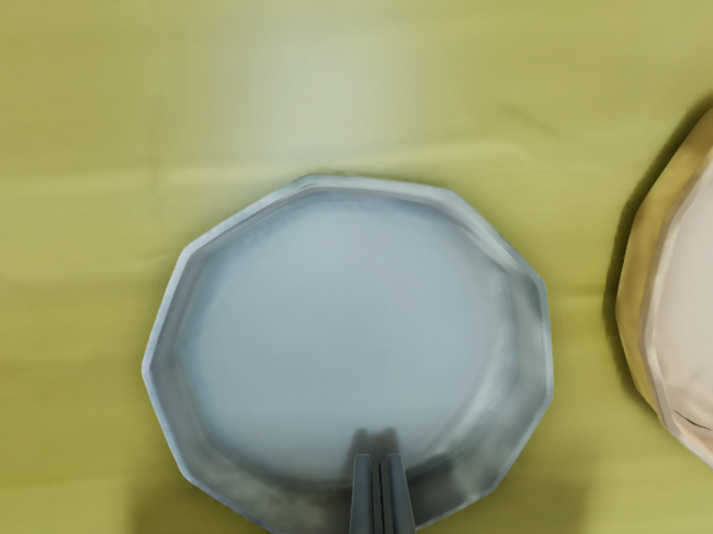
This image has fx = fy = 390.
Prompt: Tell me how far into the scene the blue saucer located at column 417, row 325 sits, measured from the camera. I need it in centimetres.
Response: about 11.6 centimetres

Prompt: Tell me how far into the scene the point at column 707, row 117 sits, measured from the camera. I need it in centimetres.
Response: about 10.3 centimetres

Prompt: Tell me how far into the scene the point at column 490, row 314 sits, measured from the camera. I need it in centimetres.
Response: about 11.7 centimetres

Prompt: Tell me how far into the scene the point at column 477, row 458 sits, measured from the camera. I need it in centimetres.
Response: about 12.6 centimetres

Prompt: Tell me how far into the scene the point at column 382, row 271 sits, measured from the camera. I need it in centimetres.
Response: about 11.1 centimetres

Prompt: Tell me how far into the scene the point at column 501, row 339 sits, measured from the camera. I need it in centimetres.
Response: about 12.0 centimetres

